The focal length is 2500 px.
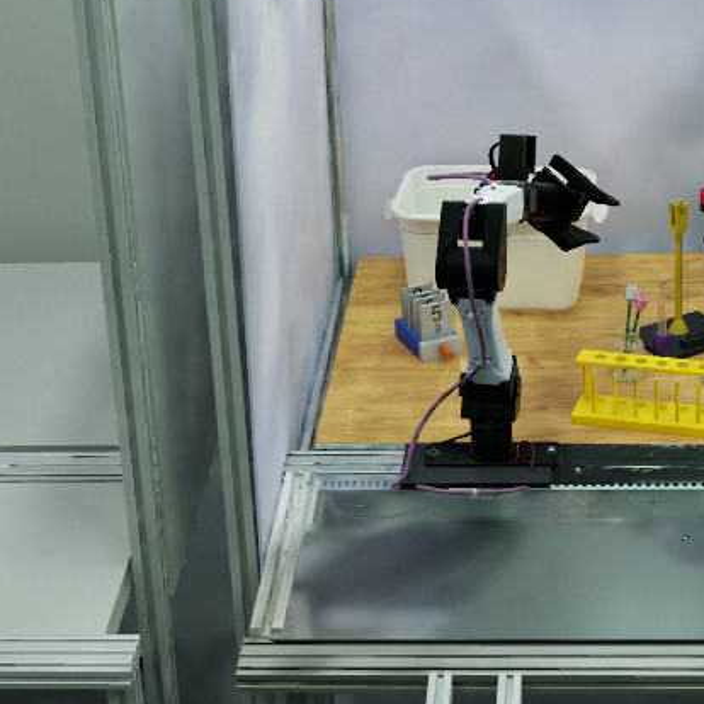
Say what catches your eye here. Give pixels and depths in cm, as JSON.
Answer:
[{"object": "black stand", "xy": [687, 330], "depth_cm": 409.0}, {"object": "blue slotted block", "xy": [408, 340], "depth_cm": 410.4}, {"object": "yellow test tube rack", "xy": [669, 422], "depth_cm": 379.8}, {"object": "numbered plate", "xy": [439, 312], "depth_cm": 405.7}]

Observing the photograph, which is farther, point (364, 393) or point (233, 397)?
point (364, 393)

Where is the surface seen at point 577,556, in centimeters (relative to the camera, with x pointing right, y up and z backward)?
(31.5, -28.6, -348.8)

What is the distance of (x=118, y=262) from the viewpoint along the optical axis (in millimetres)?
3333

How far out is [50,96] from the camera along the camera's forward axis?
14.448ft

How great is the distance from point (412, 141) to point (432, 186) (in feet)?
0.293

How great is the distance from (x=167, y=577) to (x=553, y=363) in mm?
811

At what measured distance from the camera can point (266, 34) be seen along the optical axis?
354.4 centimetres

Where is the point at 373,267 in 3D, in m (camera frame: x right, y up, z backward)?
(0.038, 0.149, -4.422)

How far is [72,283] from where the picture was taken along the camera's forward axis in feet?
14.546

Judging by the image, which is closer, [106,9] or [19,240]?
[106,9]

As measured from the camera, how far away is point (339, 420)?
3901mm

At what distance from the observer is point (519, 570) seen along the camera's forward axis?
346.3cm

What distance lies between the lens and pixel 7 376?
4107mm

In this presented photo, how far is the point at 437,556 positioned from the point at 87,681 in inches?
20.90

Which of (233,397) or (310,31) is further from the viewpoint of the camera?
(310,31)

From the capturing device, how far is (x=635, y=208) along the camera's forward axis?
4.395m

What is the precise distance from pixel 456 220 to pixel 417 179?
33.28 inches
